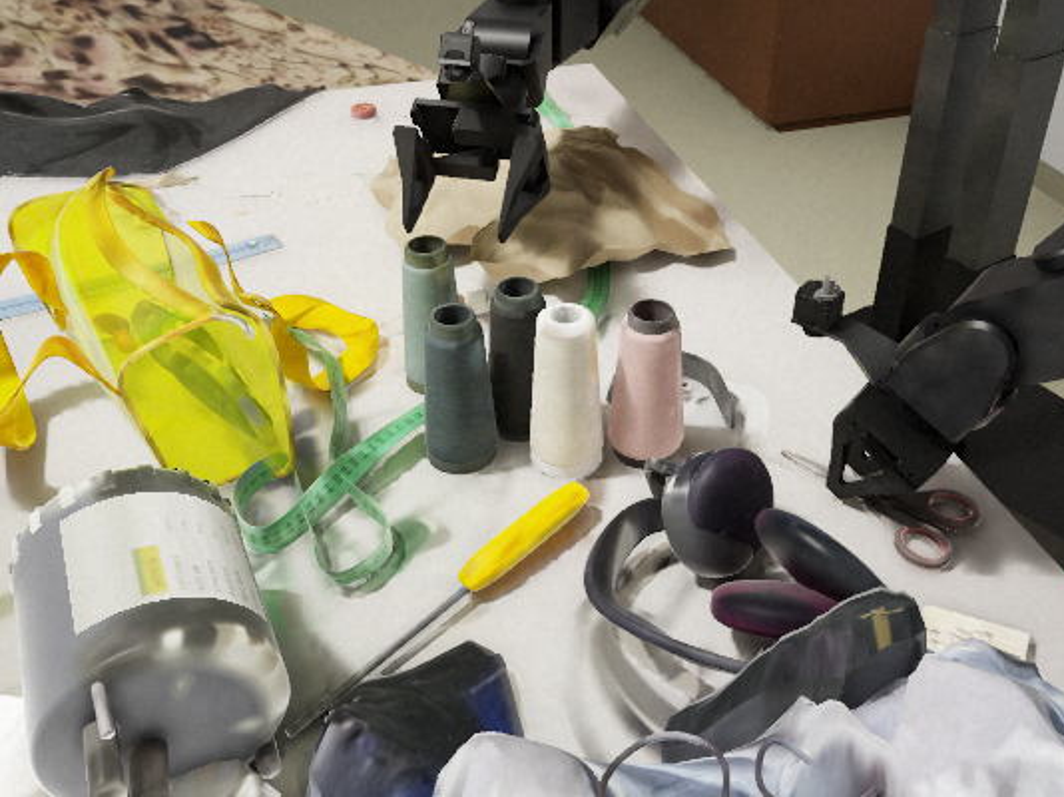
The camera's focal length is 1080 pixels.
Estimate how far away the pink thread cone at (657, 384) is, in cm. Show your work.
Actual span ≈ 4.8 cm
Endpoints: (613, 384), (683, 384)
Span in pixels = 683 - 613 = 70 px
Distance from the camera = focal length × actual span / span in pixels = 1080 × 4.8 / 70 = 74.1 cm
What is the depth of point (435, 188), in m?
0.981
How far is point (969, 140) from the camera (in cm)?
134.3
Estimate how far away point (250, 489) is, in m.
0.726
